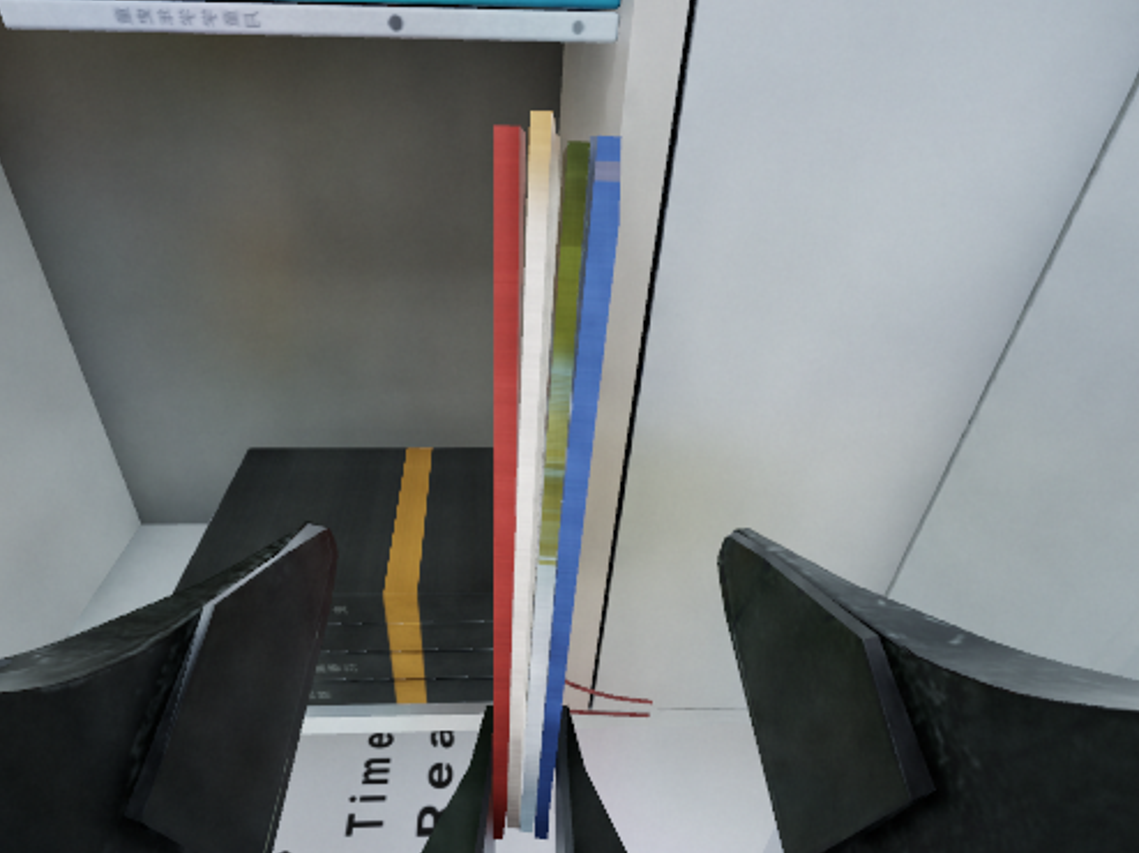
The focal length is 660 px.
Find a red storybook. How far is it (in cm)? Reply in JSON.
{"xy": [506, 340], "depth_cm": 15.9}
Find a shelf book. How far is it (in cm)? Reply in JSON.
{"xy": [443, 660], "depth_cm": 41.2}
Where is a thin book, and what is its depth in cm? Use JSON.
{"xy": [561, 323], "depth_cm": 15.9}
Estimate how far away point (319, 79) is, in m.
0.41
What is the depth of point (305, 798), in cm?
159.3
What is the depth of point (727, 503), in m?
0.35
